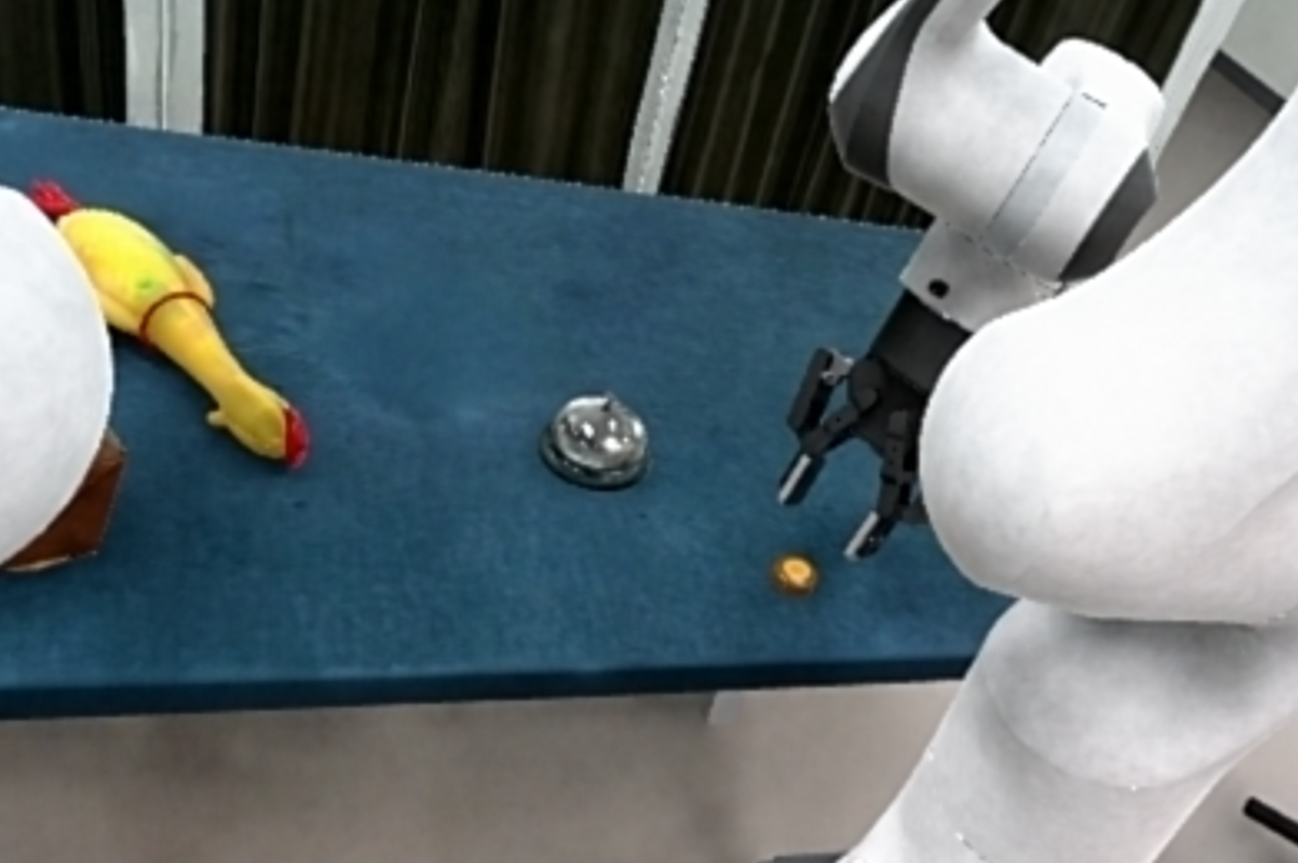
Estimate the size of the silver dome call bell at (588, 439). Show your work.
True span ≈ 7.2 cm
Opposite edges: (561, 411), (633, 484)
Apparent span = sqrt((633 - 561)^2 + (484 - 411)^2) = 103 px
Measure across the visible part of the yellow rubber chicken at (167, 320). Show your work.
True span ≈ 5.7 cm
Opposite edges: (145, 344), (205, 282)
Apparent span = sqrt((205 - 145)^2 + (344 - 282)^2) = 86 px
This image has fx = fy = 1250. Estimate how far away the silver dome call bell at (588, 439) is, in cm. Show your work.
Depth = focal length * true span / apparent span = 1250 * 7.2 / 103 = 87.4 cm
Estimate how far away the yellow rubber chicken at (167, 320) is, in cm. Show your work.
Depth = focal length * true span / apparent span = 1250 * 5.7 / 86 = 82.8 cm
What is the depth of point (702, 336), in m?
1.074
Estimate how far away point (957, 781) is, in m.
0.539
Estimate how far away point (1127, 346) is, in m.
0.391
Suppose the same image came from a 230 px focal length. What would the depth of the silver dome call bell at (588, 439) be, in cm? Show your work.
Depth = focal length * true span / apparent span = 230 * 7.2 / 103 = 16.1 cm
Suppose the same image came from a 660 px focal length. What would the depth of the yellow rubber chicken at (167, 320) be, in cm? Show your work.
Depth = focal length * true span / apparent span = 660 * 5.7 / 86 = 43.7 cm
